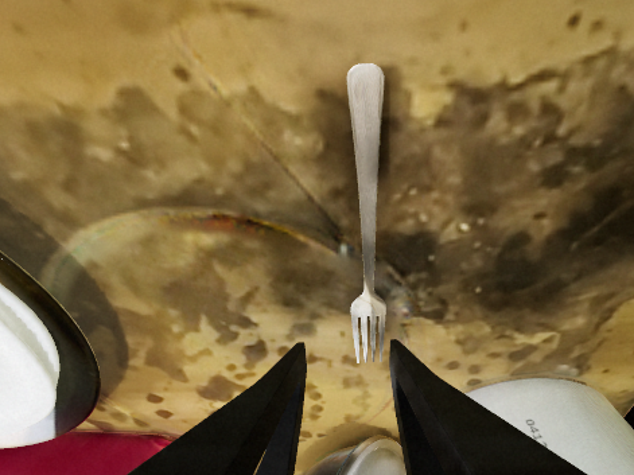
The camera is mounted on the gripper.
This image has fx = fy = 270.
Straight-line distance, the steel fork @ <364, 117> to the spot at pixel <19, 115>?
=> ~16.4 centimeters
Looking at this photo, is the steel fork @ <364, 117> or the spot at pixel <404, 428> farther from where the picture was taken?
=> the steel fork @ <364, 117>
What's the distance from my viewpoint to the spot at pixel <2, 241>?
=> ~19.3 centimeters
